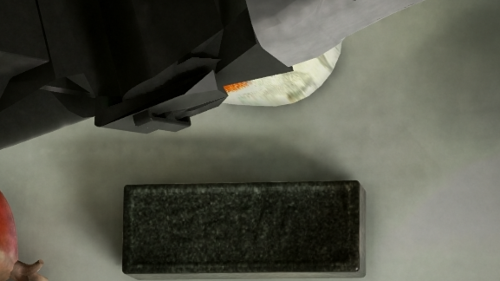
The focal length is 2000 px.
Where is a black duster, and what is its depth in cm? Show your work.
Pixel: (264, 240)
Endpoints: (123, 231), (365, 229)
Size in pixels = √((365 − 123)² + (231 − 229)²) = 242 px
Actual size ≈ 12.7 cm
Depth = focal length × actual size / size in pixels = 2000 × 12.7 / 242 = 105.0 cm
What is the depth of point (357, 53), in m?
1.07
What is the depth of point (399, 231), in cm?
105.4
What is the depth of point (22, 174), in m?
1.10
